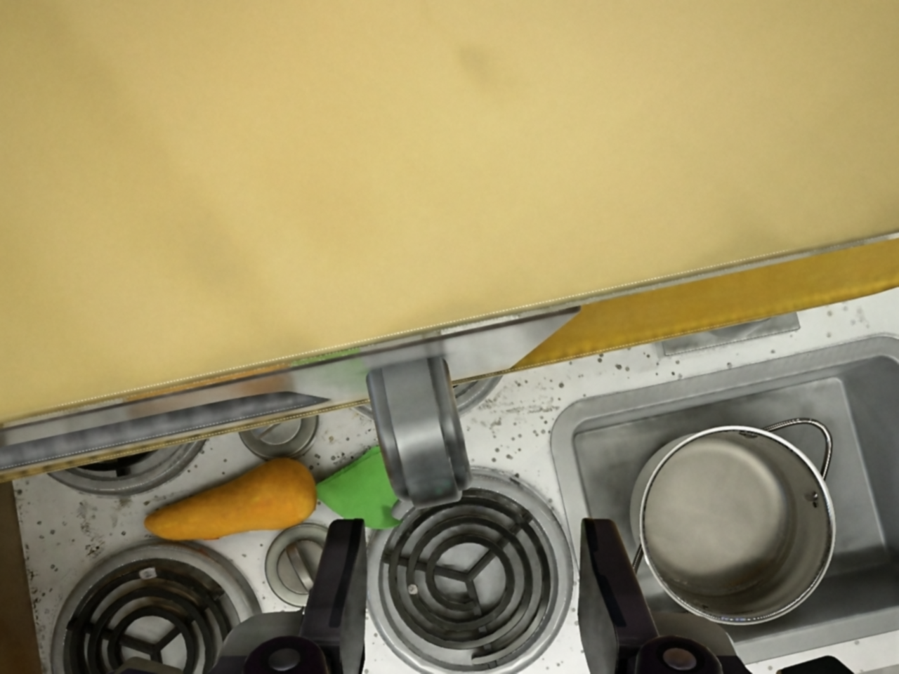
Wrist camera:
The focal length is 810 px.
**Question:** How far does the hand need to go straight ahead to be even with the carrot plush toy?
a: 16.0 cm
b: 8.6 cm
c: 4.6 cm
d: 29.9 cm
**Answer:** d: 29.9 cm

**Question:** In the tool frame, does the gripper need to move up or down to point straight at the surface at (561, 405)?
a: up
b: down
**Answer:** b: down

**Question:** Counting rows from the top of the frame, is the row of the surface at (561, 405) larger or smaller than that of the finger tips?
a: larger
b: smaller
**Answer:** b: smaller

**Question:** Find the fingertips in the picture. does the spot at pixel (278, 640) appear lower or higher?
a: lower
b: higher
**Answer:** a: lower

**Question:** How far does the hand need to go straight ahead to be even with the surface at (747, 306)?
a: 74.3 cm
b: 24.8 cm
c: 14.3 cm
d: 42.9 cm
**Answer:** c: 14.3 cm

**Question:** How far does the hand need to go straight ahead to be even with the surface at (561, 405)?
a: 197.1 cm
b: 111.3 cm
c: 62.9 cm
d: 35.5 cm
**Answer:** d: 35.5 cm

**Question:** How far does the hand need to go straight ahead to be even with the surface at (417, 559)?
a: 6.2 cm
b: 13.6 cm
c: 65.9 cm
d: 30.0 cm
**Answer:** d: 30.0 cm

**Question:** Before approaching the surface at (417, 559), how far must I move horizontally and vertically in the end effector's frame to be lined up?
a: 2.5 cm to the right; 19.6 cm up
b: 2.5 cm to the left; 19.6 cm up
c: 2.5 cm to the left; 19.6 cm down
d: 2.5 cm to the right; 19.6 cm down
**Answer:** c: 2.5 cm to the left; 19.6 cm down

